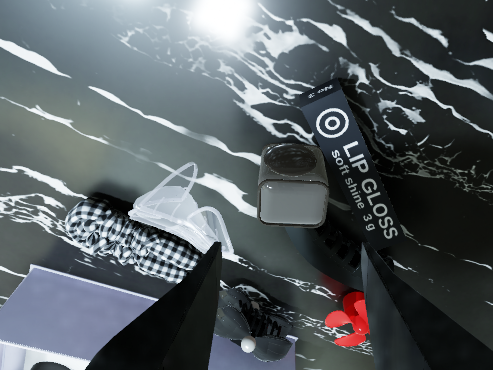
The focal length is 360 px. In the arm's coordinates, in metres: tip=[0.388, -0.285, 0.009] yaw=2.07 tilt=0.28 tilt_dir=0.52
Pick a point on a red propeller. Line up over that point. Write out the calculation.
Red propeller: pixel (353, 298)
Spot straight below the gripper: (290, 214)
Offset right in the image ≈ 0.052 m
Offset up in the image ≈ -0.116 m
Image right, in the arm's axes = (cos(yaw), sin(yaw)) = (cos(2.07), sin(2.07)) = (-0.479, 0.878)
Image up, in the arm's axes = (-sin(yaw), cos(yaw)) = (-0.878, -0.479)
Move = offset right × image right + offset up × image up = 0.052 × (-0.479, 0.878) + (-0.116) × (-0.878, -0.479) = (0.077, 0.101) m
Target = tip + move = (0.388, -0.285) + (0.077, 0.101) = (0.465, -0.184) m
Distance to move = √(0.077² + 0.101²) = 0.127 m
Lined up to begin with (within 0.02 m)? 0.127 ≥ 0.02, so no
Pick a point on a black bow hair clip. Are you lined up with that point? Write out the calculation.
Black bow hair clip: pixel (239, 326)
Spot straight below the gripper: (290, 214)
Offset right in the image ≈ -0.037 m
Offset up in the image ≈ -0.111 m
Image right, in the arm's axes = (cos(yaw), sin(yaw)) = (cos(2.07), sin(2.07)) = (-0.479, 0.878)
Image up, in the arm's axes = (-sin(yaw), cos(yaw)) = (-0.878, -0.479)
Move = offset right × image right + offset up × image up = -0.037 × (-0.479, 0.878) + (-0.111) × (-0.878, -0.479) = (0.115, 0.021) m
Target = tip + move = (0.388, -0.285) + (0.115, 0.021) = (0.503, -0.264) m
Distance to move = √(0.115² + 0.021²) = 0.117 m
Lined up (within 0.02 m)? 0.117 ≥ 0.02, so no
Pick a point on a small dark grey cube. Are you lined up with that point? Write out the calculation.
Small dark grey cube: pixel (291, 174)
Spot straight below the gripper: (290, 214)
Offset right in the image ≈ 0.000 m
Offset up in the image ≈ 0.024 m
Image right, in the arm's axes = (cos(yaw), sin(yaw)) = (cos(2.07), sin(2.07)) = (-0.479, 0.878)
Image up, in the arm's axes = (-sin(yaw), cos(yaw)) = (-0.878, -0.479)
Move = offset right × image right + offset up × image up = 0.000 × (-0.479, 0.878) + 0.024 × (-0.878, -0.479) = (-0.021, -0.011) m
Target = tip + move = (0.388, -0.285) + (-0.021, -0.011) = (0.367, -0.296) m
Distance to move = √((-0.021)² + (-0.011)²) = 0.024 m
Lined up (within 0.02 m)? 0.024 ≥ 0.02, so no
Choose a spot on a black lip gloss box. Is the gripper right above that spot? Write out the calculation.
Black lip gloss box: pixel (339, 118)
Spot straight below the gripper: (290, 214)
Offset right in the image ≈ 0.026 m
Offset up in the image ≈ 0.048 m
Image right, in the arm's axes = (cos(yaw), sin(yaw)) = (cos(2.07), sin(2.07)) = (-0.479, 0.878)
Image up, in the arm's axes = (-sin(yaw), cos(yaw)) = (-0.878, -0.479)
Move = offset right × image right + offset up × image up = 0.026 × (-0.479, 0.878) + 0.048 × (-0.878, -0.479) = (-0.055, 0.000) m
Target = tip + move = (0.388, -0.285) + (-0.055, 0.000) = (0.333, -0.285) m
Distance to move = √((-0.055)² + 0.000²) = 0.055 m
Lined up (within 0.02 m)? 0.055 ≥ 0.02, so no
